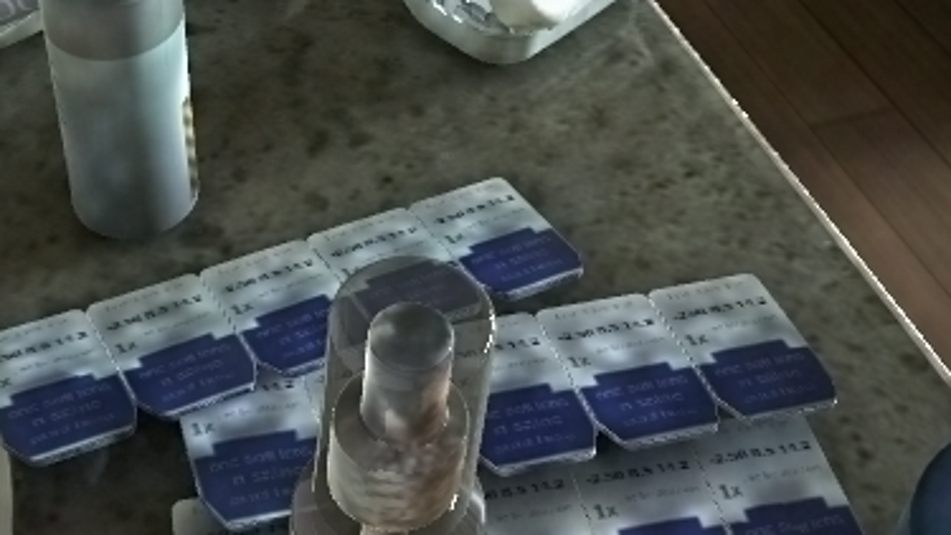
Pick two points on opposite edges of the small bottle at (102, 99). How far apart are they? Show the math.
Physical size ≈ 3.3 cm
Edge pixels: (55, 105), (189, 89)
Apparent size = √((189 - 55)² + (105 - 89)²) = 135 px
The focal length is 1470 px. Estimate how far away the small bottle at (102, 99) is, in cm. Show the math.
Distance from the camera = focal length × physical size / apparent size = 1470 × 3.3 / 135 = 35.9 cm
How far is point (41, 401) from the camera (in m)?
0.325
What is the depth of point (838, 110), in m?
1.797
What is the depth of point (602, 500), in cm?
32.3
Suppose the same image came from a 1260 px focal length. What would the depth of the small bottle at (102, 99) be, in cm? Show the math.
Distance from the camera = focal length × physical size / apparent size = 1260 × 3.3 / 135 = 30.8 cm
